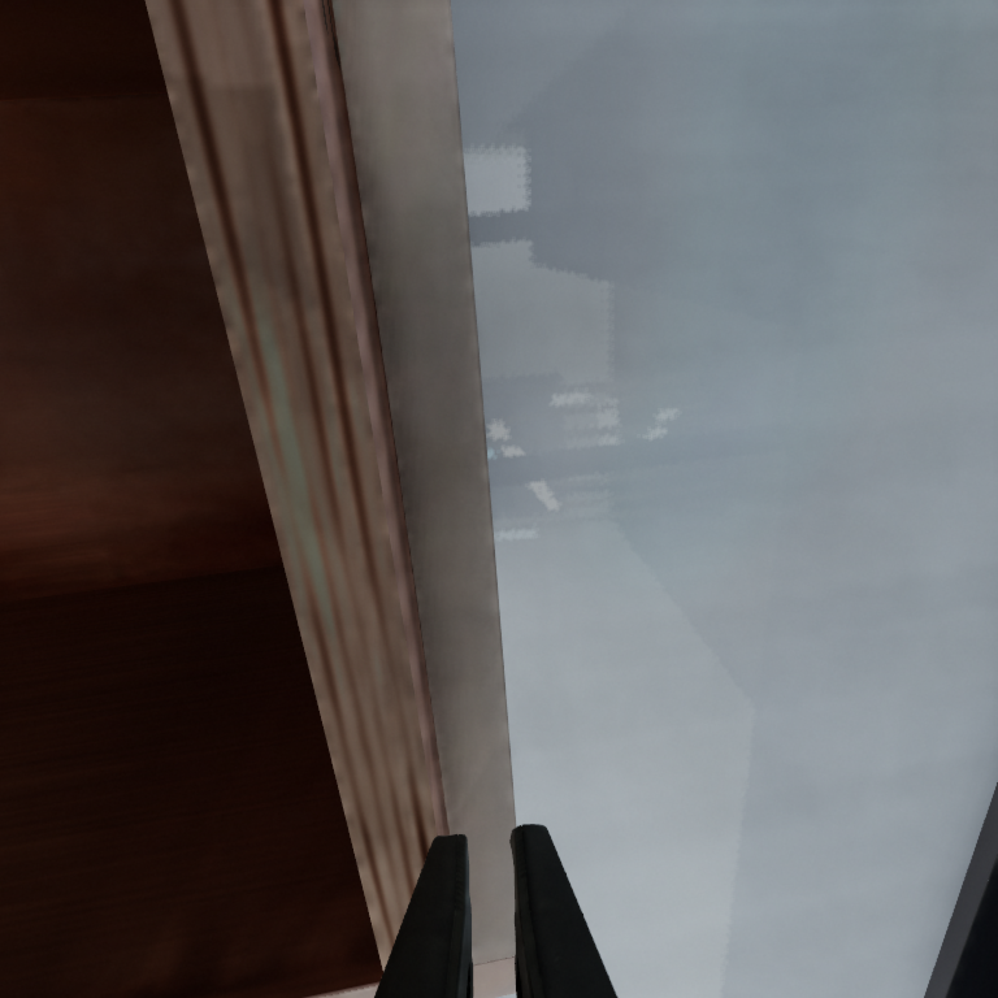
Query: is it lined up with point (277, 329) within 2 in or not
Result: No.
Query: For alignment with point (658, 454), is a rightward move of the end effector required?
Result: Yes.
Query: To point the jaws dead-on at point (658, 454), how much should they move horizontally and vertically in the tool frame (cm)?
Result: Go 13.5 cm to the right and 7.6 cm down.
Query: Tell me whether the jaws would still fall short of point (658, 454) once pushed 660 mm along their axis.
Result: No.
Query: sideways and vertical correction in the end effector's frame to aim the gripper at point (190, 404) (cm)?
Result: The in-plane displacement from the gripper axis to point (190, 404) amounts to 17.7 cm to the left and 2.2 cm down.
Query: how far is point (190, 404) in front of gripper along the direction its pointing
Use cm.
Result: That'd be 32.5 cm.
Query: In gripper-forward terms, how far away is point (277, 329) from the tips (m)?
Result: That'd be 0.022 m.
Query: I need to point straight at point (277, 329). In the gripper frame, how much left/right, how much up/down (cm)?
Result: To center point (277, 329) on the tool axis, the gripper moves 2.7 cm to the left and 7.3 cm up.
